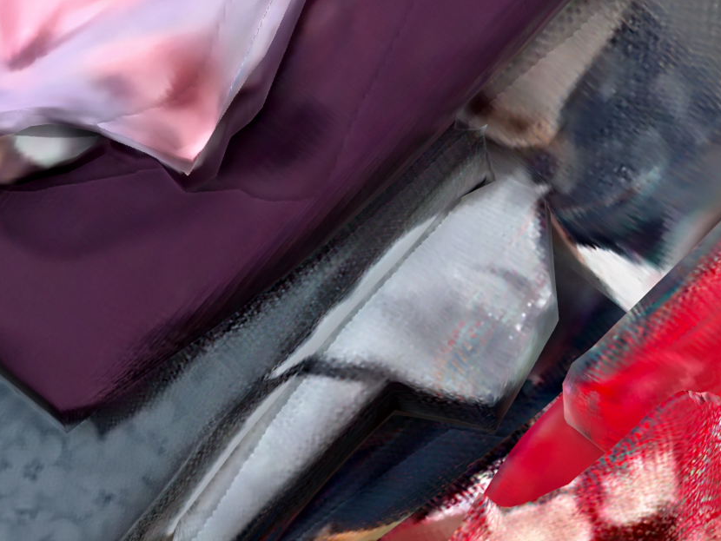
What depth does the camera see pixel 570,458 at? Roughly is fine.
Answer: approx. 0.90 m
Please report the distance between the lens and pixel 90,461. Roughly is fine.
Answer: approx. 0.91 m
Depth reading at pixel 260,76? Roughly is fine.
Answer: approx. 0.91 m
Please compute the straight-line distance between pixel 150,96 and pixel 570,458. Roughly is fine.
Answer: approx. 0.16 m
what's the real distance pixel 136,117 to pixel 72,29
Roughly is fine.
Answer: approx. 0.05 m
